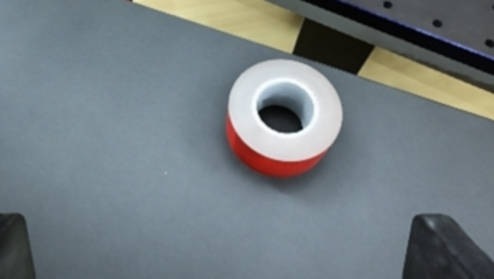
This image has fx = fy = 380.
Input: Are you pointing at the point at 135,96 closely enough that the miss is under 0.03 metres?
Output: no
Input: Is the red tape roll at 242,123 less than 0.04 metres from the gripper's fingertips?
Output: no
Input: After a 0.046 metres push forward along its pointing axis, is the end effector still shy of the point at 135,96?
Output: yes
Input: How far ahead, along the approach direction, is the point at 365,149 from the gripper fingers? Reply in plain English.
Output: Approx. 0.087 metres.
